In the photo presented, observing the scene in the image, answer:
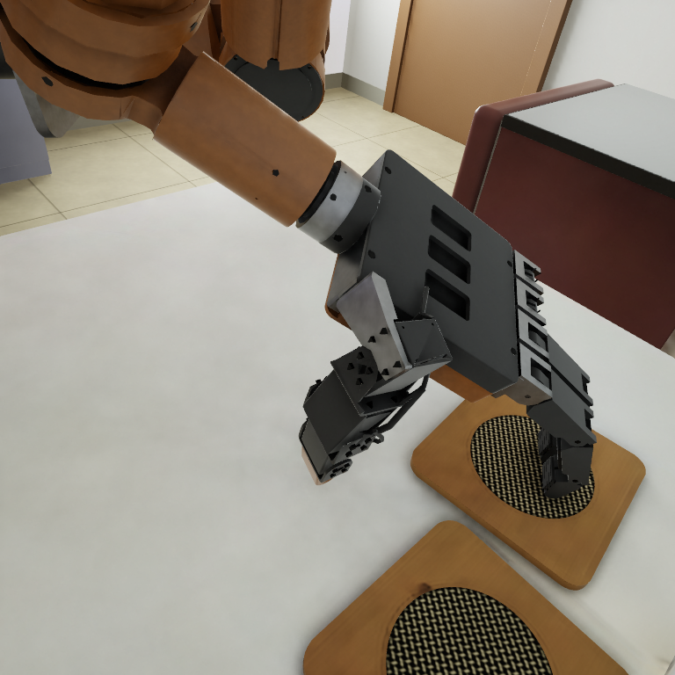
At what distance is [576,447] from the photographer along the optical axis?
1.172 ft

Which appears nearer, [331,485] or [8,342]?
[331,485]

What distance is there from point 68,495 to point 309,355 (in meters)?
0.232

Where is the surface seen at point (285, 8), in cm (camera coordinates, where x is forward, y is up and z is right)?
(47.4, 28.9, -4.6)

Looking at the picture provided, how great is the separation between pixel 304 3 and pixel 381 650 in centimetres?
50.7

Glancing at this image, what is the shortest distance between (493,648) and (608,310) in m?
0.750

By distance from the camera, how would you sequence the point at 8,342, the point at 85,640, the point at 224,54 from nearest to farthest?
1. the point at 85,640
2. the point at 8,342
3. the point at 224,54

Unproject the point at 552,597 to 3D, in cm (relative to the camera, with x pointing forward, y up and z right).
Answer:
(36.5, -17.6, 14.5)

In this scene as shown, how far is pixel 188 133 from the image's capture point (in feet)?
0.864

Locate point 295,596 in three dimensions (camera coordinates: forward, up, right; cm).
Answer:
(34.6, -16.6, -2.7)

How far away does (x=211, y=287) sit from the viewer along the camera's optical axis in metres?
0.579

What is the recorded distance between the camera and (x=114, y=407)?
1.454ft

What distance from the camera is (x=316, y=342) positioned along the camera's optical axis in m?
0.532

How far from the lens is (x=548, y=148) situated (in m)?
0.903

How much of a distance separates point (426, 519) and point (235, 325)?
10.31 inches

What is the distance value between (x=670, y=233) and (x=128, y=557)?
84.5 cm

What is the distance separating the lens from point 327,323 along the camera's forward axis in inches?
21.86

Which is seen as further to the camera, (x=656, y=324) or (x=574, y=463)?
(x=656, y=324)

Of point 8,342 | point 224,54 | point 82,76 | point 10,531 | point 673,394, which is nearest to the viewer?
point 82,76

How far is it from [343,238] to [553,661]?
28.3cm

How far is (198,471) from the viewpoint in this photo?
40.7cm

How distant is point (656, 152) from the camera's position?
2.872 feet
